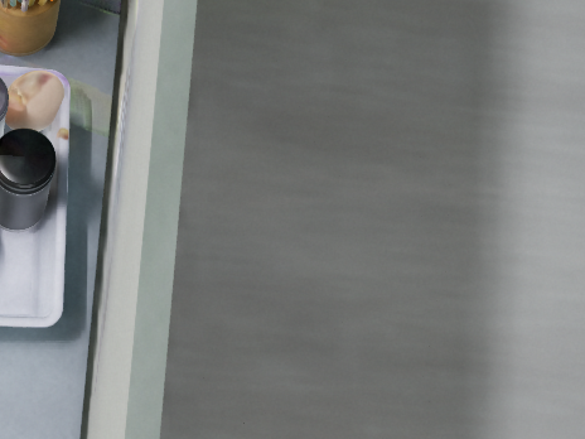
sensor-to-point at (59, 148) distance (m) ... 2.88
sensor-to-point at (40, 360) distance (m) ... 2.91
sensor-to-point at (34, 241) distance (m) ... 2.94
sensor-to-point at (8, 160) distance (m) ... 2.75
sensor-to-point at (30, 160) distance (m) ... 2.75
